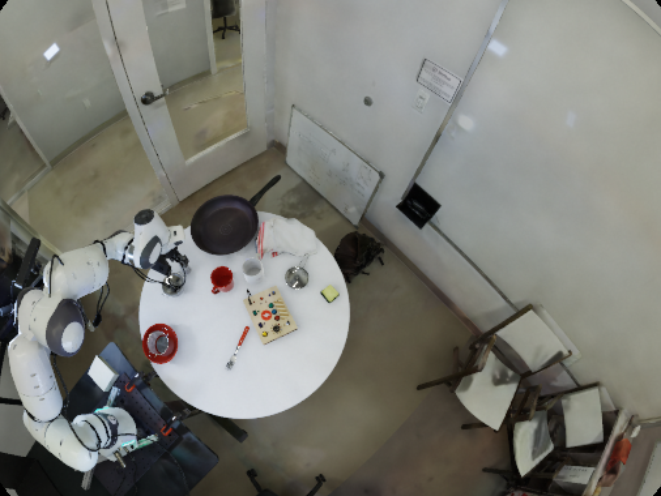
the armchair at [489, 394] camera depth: 134.2 centimeters.
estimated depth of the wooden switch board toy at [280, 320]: 104.3 centimeters.
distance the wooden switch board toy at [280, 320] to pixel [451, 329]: 143.2 centimeters.
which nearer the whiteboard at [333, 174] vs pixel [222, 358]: Pixel [222, 358].
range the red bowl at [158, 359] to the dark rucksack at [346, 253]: 116.5 centimeters.
